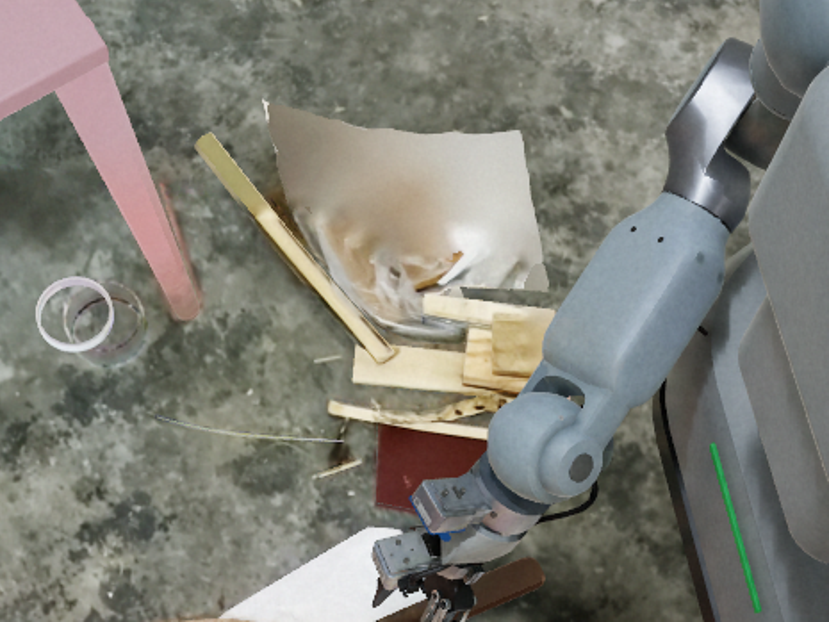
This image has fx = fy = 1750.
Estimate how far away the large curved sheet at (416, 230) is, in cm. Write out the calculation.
Real size ≈ 28.1 cm
Edge pixels: (290, 215), (541, 245)
Apparent size = √((541 - 290)² + (245 - 215)²) = 253 px
Distance from the camera = focal length × real size / apparent size = 1750 × 28.1 / 253 = 194.4 cm
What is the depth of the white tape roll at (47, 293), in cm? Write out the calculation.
Real size ≈ 8.4 cm
Edge pixels: (41, 331), (108, 297)
Apparent size = √((108 - 41)² + (331 - 297)²) = 75 px
Distance from the camera = focal length × real size / apparent size = 1750 × 8.4 / 75 = 196.0 cm
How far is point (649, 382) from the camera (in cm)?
151.0
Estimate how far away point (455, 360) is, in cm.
188.7
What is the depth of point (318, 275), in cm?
190.8
